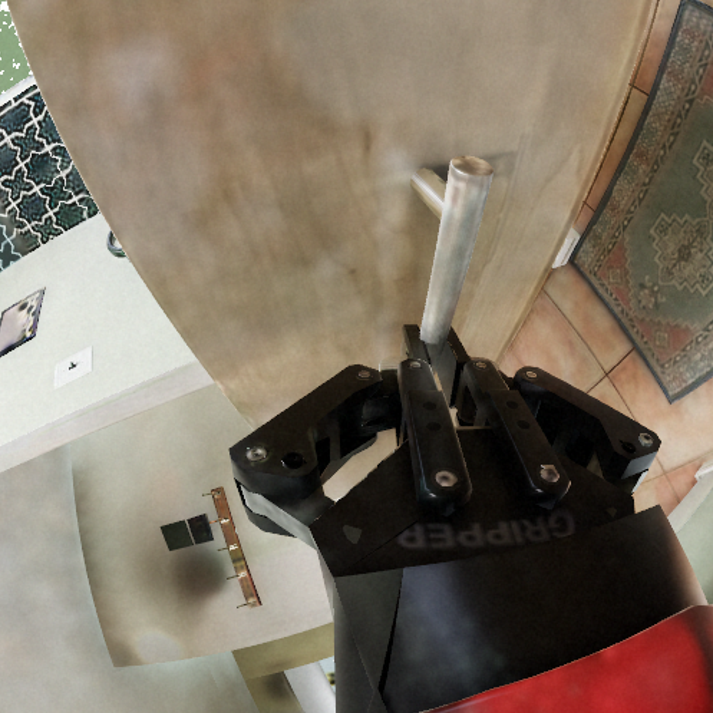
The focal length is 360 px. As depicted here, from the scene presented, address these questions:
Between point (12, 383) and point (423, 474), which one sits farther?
point (12, 383)

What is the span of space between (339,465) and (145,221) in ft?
0.315

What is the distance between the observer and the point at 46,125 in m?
0.633

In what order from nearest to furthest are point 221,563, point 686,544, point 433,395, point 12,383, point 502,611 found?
point 502,611 < point 433,395 < point 686,544 < point 12,383 < point 221,563

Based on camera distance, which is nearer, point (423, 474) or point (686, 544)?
point (423, 474)

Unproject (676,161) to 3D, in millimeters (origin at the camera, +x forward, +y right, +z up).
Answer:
(458, 651, 404)

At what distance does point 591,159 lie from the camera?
0.405 ft

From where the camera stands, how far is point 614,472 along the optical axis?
0.083 meters

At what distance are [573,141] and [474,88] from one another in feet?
0.198

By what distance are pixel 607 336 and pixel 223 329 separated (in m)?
1.045

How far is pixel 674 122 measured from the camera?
41.4 cm

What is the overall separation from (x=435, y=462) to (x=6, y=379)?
109.0 cm

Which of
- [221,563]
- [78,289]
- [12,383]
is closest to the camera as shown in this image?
[12,383]

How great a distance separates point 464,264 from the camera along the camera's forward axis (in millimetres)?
107

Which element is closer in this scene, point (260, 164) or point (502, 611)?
point (502, 611)

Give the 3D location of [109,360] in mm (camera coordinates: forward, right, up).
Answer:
(653, -528, -6)

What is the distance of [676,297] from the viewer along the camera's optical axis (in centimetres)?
58.9

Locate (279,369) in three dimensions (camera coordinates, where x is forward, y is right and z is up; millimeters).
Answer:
(171, -37, -6)

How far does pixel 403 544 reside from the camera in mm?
67

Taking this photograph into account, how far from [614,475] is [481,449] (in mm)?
44

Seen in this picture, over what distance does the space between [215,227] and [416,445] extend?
0.269 feet

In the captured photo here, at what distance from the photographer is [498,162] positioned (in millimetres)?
113

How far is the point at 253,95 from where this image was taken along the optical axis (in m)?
0.069
